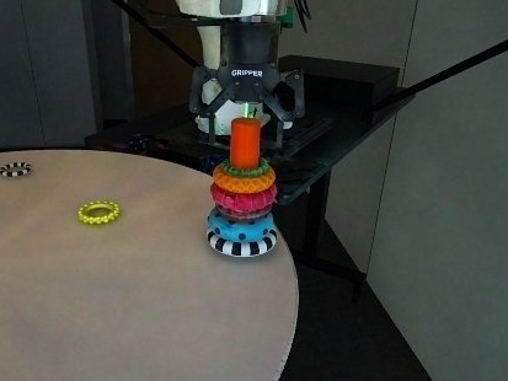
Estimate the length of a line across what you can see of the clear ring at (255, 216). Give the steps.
True size ≈ 7.3 cm
Edge pixels: (217, 212), (269, 213)
Size in the image = sqrt((269 - 217)^2 + (213 - 212)^2) = 52 px
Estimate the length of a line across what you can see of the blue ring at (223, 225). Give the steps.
True size ≈ 8.9 cm
Edge pixels: (209, 223), (270, 228)
Size in the image = sqrt((270 - 209)^2 + (228 - 223)^2) = 61 px
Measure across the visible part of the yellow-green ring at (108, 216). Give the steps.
True size ≈ 6.9 cm
Edge pixels: (77, 212), (119, 212)
Size in the image = 119 - 77 = 42 px
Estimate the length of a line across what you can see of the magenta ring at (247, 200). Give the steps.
True size ≈ 8.6 cm
Edge pixels: (212, 196), (274, 198)
Size in the image = sqrt((274 - 212)^2 + (198 - 196)^2) = 62 px
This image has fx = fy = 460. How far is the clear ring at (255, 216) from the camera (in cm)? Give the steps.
Distance from the camera = focal length * true size / size in the image = 460 * 7.3 / 52 = 64.6 cm
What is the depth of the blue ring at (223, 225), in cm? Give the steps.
Distance from the camera = focal length * true size / size in the image = 460 * 8.9 / 61 = 67.1 cm
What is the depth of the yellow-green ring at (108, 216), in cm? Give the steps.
Distance from the camera = focal length * true size / size in the image = 460 * 6.9 / 42 = 75.6 cm
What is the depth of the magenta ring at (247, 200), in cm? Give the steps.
Distance from the camera = focal length * true size / size in the image = 460 * 8.6 / 62 = 63.8 cm
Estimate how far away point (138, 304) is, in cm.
57.9
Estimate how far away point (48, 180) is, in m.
0.912
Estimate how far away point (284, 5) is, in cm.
54.6
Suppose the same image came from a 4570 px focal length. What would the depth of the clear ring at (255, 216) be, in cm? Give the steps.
Distance from the camera = focal length * true size / size in the image = 4570 * 7.3 / 52 = 641.6 cm
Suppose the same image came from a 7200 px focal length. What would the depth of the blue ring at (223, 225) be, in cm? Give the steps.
Distance from the camera = focal length * true size / size in the image = 7200 * 8.9 / 61 = 1050.5 cm
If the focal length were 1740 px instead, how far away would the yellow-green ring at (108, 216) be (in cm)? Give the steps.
Distance from the camera = focal length * true size / size in the image = 1740 * 6.9 / 42 = 285.9 cm
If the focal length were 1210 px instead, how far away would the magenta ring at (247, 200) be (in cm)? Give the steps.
Distance from the camera = focal length * true size / size in the image = 1210 * 8.6 / 62 = 167.8 cm
